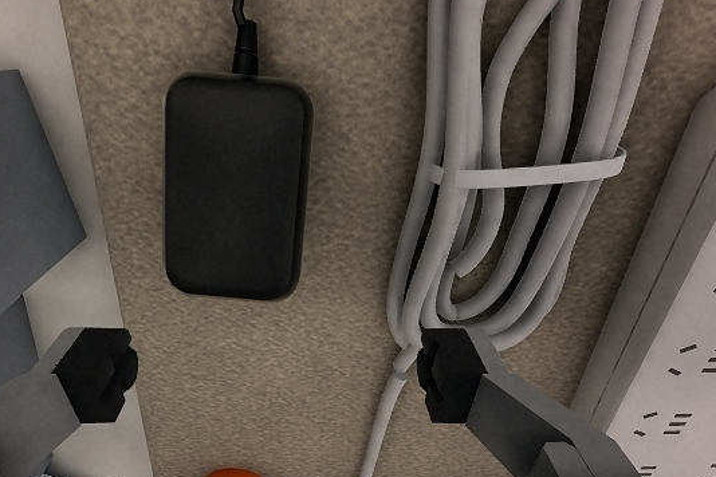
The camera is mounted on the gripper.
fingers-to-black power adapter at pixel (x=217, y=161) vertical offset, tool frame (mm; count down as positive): -37
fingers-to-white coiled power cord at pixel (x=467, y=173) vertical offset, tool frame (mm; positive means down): -31
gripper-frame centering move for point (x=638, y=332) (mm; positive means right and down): [152, 40]
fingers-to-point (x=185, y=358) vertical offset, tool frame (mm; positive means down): 85
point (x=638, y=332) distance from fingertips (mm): 165
